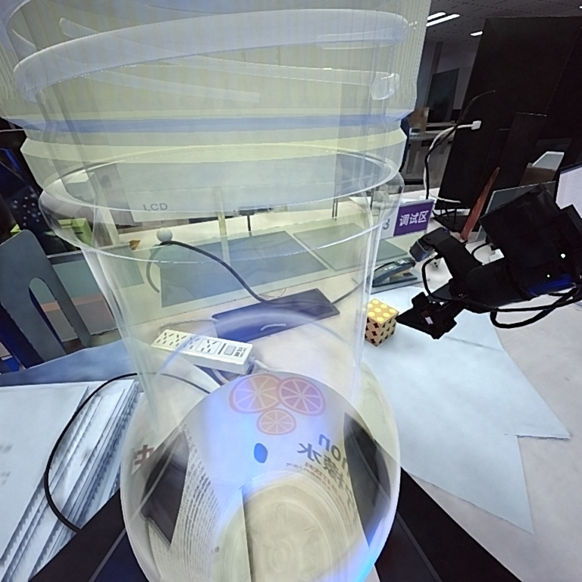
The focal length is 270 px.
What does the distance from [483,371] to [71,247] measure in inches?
32.91

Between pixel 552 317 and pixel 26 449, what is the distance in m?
0.89

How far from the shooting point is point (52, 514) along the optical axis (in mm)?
246

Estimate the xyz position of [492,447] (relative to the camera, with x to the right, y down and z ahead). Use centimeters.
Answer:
(26.6, 20.6, 36.0)

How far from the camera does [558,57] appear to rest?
2.550 ft

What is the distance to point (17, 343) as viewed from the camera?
0.38m

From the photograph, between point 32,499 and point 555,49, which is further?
point 555,49

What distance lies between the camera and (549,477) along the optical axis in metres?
0.33

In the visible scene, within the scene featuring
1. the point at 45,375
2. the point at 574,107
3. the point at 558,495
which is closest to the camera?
the point at 558,495

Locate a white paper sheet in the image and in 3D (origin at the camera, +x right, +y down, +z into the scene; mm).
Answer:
[523, 407], at (346, 173, 408)

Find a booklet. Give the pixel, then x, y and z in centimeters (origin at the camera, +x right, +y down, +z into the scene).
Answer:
[81, 430], at (-23.9, 15.8, 31.2)

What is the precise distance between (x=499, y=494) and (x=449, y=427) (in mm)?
82

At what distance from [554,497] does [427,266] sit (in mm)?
564

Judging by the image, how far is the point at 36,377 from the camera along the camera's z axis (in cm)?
37.3

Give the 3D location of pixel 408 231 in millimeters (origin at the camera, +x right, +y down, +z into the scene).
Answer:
(324, -165, 758)

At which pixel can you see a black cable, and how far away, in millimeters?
(63, 517), 241 millimeters

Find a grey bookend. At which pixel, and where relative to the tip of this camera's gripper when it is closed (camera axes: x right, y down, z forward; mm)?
[26,261], offset (-380, -93, 304)

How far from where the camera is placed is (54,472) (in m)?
0.27

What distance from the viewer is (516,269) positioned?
0.30m

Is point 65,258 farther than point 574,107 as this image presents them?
No

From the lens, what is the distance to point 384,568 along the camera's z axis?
6.8 cm
